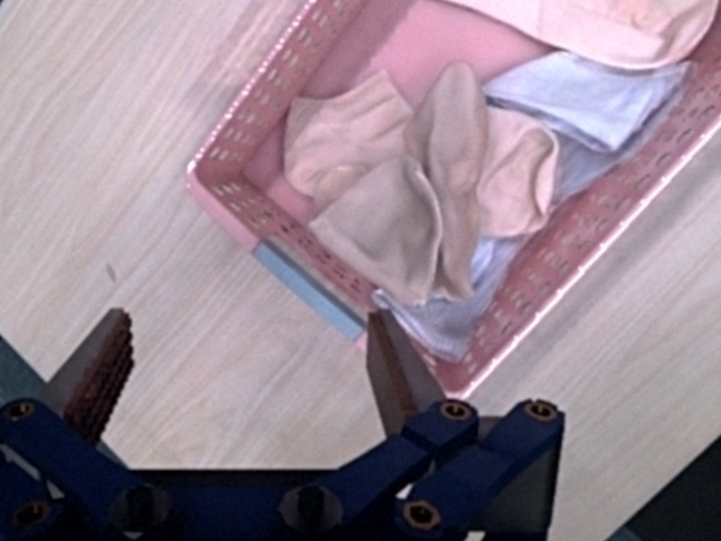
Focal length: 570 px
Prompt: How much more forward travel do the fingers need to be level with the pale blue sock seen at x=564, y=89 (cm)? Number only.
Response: 17.2

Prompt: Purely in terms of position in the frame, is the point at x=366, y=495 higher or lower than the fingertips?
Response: lower

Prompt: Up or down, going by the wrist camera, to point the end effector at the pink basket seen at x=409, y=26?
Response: up

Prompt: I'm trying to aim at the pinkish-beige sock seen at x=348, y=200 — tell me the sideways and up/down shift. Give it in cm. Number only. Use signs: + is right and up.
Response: (5.2, 0.5)

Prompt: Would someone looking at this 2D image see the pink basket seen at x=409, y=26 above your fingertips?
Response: yes

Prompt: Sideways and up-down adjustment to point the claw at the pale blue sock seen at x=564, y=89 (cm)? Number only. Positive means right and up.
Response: (18.5, 7.0)

